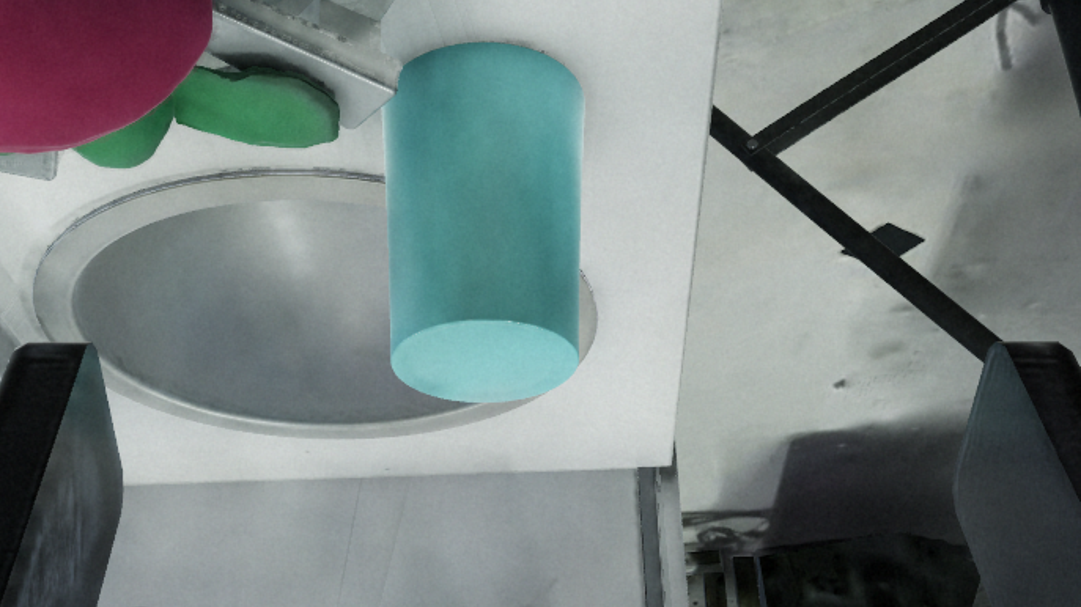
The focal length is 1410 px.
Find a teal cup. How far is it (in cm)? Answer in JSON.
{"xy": [460, 255], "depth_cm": 28.4}
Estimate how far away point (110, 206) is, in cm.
36.2
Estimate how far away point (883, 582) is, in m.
1.903
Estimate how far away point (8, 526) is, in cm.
11.2
